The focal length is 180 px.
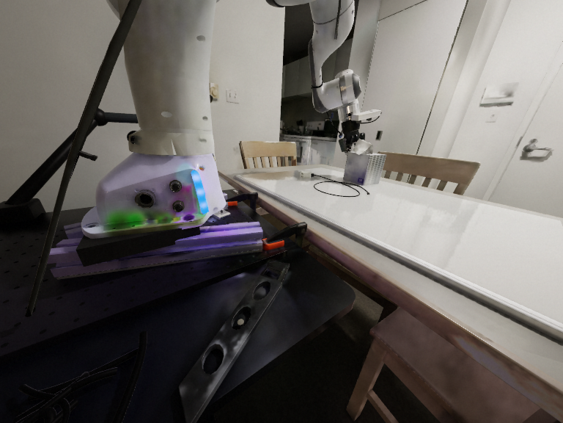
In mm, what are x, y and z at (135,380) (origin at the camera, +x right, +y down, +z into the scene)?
(-130, 150, 163)

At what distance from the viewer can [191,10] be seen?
214 mm

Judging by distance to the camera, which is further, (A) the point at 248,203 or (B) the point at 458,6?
(B) the point at 458,6

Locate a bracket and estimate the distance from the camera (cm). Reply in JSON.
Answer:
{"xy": [199, 388], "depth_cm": 16.5}

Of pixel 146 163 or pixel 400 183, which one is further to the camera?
pixel 400 183

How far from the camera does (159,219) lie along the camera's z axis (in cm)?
29.3

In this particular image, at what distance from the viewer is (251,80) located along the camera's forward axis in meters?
1.652

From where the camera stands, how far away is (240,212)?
0.508m

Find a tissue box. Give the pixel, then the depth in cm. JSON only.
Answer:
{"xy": [361, 164], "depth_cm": 77.8}

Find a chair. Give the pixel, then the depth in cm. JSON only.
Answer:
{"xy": [433, 167], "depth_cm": 88.4}

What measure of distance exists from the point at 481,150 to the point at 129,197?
2817 mm

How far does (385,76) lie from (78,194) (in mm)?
2954

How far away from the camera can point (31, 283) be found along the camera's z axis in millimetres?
255

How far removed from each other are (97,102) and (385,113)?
250.8 cm

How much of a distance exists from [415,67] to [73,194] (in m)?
3.038

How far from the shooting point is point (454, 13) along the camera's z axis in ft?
4.889

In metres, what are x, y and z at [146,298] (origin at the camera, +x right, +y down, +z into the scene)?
(-0.178, 0.115, 0.242)

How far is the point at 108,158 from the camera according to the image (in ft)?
4.271

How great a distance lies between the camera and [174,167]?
0.925 ft

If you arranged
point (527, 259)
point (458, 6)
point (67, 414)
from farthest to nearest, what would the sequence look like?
point (458, 6)
point (527, 259)
point (67, 414)
